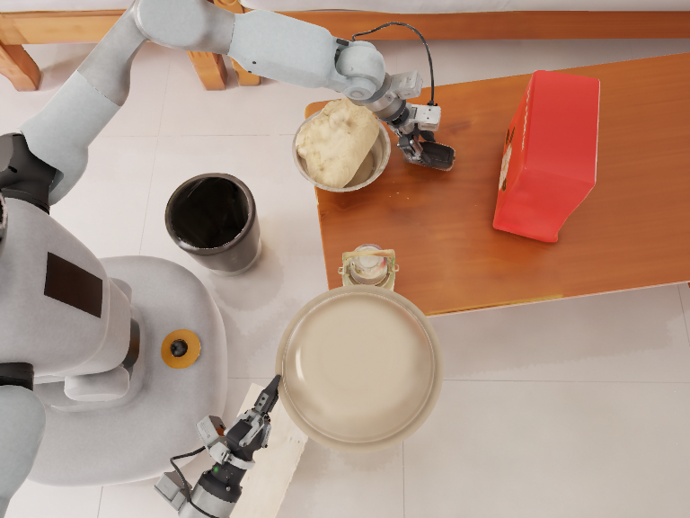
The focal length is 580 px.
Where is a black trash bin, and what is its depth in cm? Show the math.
Location: (232, 226)
Opposite edges: (178, 187), (259, 254)
Size in pixels = sqrt((259 - 178)^2 + (254 - 187)^2) = 105 px
Actual size: about 30.9 cm
Depth = focal length * actual size / size in pixels = 580 * 30.9 / 105 = 170.7 cm
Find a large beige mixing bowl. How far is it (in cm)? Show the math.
Location: (357, 371)
Opposite edges: (299, 428), (418, 309)
Size in pixels = sqrt((418 - 299)^2 + (428 - 309)^2) = 168 px
Actual size: about 26.6 cm
Depth = focal length * actual size / size in pixels = 580 * 26.6 / 168 = 91.8 cm
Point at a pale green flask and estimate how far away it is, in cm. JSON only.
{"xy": [390, 274], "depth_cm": 111.8}
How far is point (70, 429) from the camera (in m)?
1.32
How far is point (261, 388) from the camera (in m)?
1.39
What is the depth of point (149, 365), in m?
1.36
